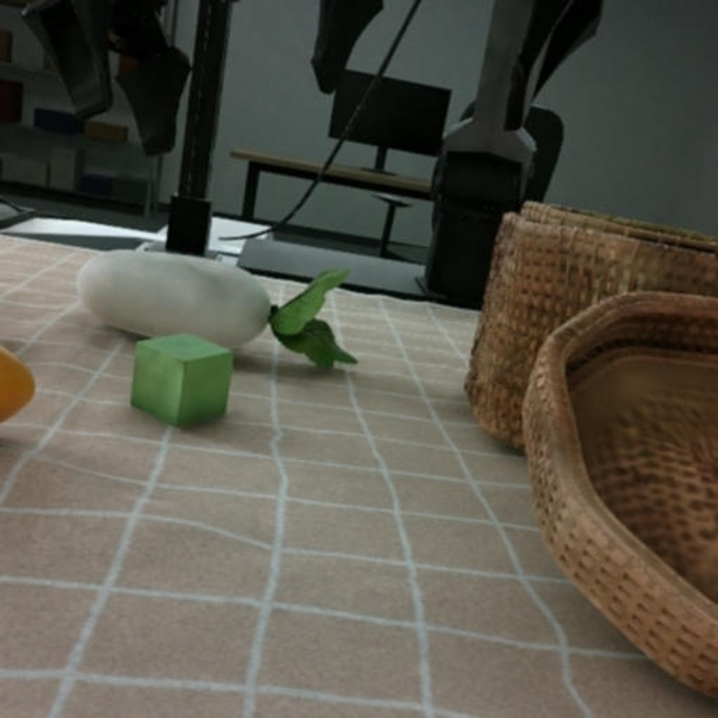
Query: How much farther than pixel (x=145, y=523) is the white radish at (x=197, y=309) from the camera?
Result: Around 18.8 cm deeper.
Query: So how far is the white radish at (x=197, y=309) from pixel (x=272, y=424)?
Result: Straight line: 10.5 cm.
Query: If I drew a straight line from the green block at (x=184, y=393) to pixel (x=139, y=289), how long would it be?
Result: roughly 12.7 cm
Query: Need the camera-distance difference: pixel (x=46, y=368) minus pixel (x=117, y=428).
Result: Around 5.4 cm deeper.
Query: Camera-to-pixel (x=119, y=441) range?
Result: It's 33.9 cm away.
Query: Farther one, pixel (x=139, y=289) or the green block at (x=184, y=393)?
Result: Pixel (x=139, y=289) is further.
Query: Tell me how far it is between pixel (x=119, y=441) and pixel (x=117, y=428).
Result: Around 1.4 cm, point to point.
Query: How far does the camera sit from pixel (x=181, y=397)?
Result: 36.0 cm from the camera.
